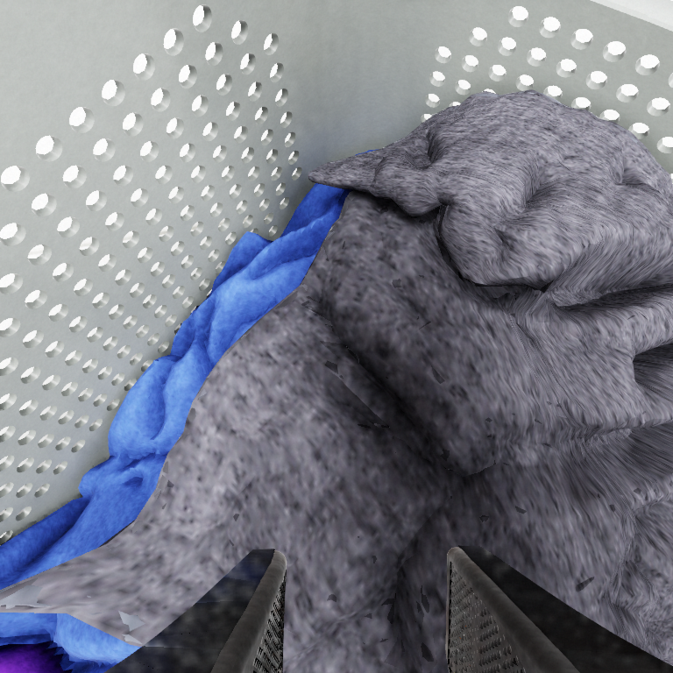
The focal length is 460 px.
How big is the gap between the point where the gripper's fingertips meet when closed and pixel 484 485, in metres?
0.076

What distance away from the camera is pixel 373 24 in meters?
0.158

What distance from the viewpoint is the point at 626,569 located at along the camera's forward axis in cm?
13.8

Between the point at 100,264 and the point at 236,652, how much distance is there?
9.73 inches

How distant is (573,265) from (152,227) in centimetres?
13.1

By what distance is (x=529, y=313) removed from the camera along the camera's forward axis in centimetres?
14.4

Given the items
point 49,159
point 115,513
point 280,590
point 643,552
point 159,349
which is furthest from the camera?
point 159,349

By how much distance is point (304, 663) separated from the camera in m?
0.153

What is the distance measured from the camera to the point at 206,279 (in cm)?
19.5

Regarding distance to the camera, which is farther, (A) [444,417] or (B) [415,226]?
(B) [415,226]

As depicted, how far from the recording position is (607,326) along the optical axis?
12.9cm

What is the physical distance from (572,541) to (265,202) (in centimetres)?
16.5

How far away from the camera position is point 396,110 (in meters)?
0.193

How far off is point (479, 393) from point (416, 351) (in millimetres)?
23

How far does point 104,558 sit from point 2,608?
0.027 meters

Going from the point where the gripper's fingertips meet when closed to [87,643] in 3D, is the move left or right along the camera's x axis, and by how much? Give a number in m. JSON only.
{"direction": "left", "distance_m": 0.083}

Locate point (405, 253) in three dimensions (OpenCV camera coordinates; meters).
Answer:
(0.024, -0.028, 0.158)

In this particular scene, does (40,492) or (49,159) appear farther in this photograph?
(40,492)

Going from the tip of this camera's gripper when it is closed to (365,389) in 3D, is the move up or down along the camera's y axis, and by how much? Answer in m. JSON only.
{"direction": "up", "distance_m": 0.031}

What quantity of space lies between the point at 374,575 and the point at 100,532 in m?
0.105

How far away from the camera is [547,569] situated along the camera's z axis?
135 millimetres

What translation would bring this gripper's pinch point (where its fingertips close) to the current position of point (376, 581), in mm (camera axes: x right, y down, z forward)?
(7, 28, 57)

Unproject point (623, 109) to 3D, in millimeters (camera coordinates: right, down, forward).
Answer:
(93, -73, 149)

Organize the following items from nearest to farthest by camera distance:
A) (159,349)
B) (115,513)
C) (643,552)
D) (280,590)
1. (280,590)
2. (643,552)
3. (115,513)
4. (159,349)

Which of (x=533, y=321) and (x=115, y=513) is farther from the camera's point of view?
(x=115, y=513)

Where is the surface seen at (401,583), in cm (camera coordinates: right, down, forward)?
(2.2, 8.1, 15.2)

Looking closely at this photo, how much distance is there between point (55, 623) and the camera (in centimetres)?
17.1
